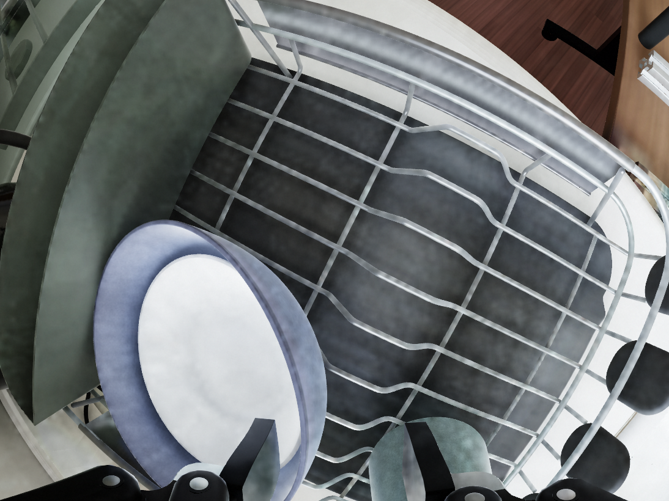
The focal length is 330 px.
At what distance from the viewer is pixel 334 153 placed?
23.7 cm

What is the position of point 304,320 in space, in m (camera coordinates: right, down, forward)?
(-0.014, 0.032, 0.148)

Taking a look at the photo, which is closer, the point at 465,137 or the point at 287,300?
the point at 287,300

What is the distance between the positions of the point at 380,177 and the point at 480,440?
20.2 centimetres

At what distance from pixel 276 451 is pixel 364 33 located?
0.192m

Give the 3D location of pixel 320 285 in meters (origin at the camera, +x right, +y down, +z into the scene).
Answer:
(-0.009, 0.023, 0.214)

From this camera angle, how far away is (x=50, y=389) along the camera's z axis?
0.151 metres

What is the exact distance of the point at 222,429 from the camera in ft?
0.632

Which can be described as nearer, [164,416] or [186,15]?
[186,15]

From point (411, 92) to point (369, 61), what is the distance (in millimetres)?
32

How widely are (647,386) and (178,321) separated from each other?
300mm

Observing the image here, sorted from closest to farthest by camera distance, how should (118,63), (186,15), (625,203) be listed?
(186,15)
(118,63)
(625,203)

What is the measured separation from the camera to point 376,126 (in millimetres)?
230

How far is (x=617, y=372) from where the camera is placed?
141mm

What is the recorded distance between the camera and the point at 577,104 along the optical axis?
1.013 meters

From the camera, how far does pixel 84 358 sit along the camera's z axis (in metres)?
0.182

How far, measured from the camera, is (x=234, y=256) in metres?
0.131
